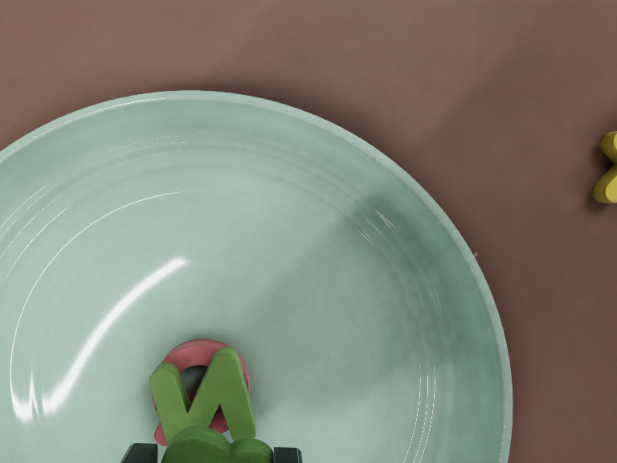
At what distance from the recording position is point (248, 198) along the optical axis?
0.630 ft

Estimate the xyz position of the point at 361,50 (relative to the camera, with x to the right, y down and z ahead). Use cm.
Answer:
(1.8, -6.3, 19.5)

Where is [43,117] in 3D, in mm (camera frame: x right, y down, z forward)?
(-92, -40, 188)

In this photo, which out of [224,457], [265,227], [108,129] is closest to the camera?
[224,457]

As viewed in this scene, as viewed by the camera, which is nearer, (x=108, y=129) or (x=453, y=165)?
(x=108, y=129)

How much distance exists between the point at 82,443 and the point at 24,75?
13.1 centimetres

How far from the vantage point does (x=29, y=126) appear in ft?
0.617

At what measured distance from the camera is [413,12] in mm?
195

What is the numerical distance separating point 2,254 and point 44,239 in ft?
0.047

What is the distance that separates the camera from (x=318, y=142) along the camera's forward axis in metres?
0.176

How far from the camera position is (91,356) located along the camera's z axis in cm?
19.0

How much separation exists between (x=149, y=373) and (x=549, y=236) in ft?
0.494

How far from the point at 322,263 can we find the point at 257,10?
9.0 centimetres

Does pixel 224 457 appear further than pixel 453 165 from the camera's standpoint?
No

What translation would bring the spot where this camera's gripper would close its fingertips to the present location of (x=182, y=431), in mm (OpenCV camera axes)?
(-10, -15, -2)

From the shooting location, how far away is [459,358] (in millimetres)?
192

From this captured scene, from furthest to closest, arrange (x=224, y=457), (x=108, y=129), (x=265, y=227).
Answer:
(x=265, y=227), (x=108, y=129), (x=224, y=457)

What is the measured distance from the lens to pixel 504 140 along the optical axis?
7.92 inches

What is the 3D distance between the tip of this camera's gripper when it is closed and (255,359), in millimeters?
52

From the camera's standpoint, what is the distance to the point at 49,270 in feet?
0.618

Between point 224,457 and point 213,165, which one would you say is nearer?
point 224,457

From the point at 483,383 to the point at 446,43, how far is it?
0.116m

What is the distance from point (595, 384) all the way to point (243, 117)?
160mm

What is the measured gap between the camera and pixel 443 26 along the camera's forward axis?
0.196 metres

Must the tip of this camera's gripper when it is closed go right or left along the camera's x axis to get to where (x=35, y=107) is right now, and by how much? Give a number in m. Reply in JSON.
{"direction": "left", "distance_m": 0.071}

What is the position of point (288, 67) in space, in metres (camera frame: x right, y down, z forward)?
(-0.007, -0.057, 0.193)
